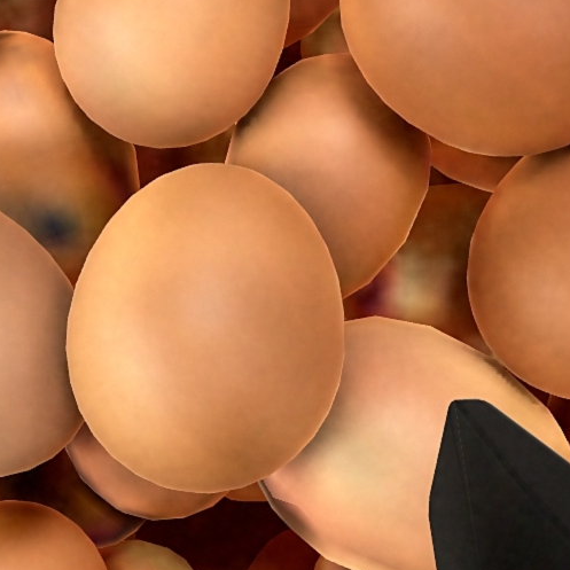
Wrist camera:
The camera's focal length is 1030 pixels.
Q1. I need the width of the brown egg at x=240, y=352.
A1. around 3.8cm

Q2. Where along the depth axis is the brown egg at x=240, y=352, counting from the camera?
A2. around 13.2cm

